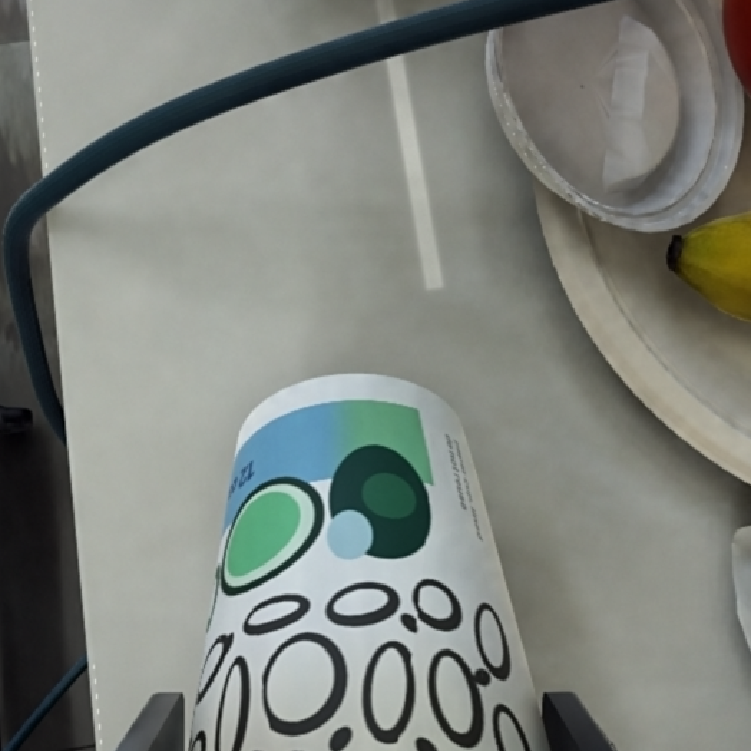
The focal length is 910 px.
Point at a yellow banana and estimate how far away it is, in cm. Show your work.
Position in the image: (748, 277)
Endpoints: (744, 212), (744, 320)
Apparent size = 320 − 212 = 108 px
Real size ≈ 3.2 cm
Depth = focal length × real size / apparent size = 910 × 3.2 / 108 = 27.0 cm
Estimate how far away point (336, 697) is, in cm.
15.4
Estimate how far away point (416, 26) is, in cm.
22.7
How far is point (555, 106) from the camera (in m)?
0.26
